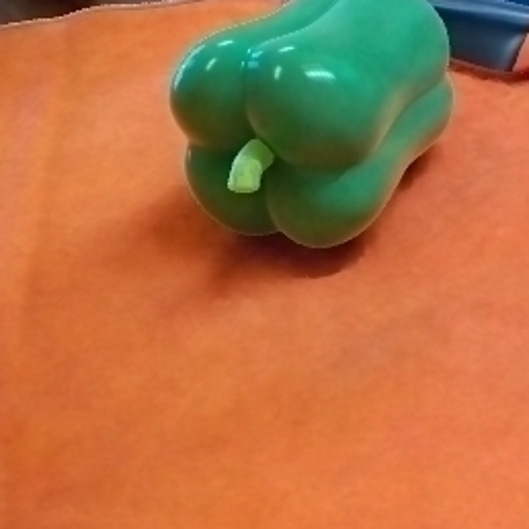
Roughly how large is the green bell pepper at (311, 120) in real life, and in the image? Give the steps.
Real size ~ 6.0 cm
Edge pixels: (186, 182), (448, 54)
Size in pixels = sqrt((448 - 186)**2 + (182 - 54)**2) = 292 px
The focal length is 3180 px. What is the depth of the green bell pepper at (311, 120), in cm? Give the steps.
Depth = focal length * real size / size in pixels = 3180 * 6.0 / 292 = 65.3 cm
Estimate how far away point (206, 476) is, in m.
0.582
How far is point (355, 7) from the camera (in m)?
0.649
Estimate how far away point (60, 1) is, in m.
0.751
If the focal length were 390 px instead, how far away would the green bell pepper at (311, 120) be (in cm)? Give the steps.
Depth = focal length * real size / size in pixels = 390 * 6.0 / 292 = 8.0 cm
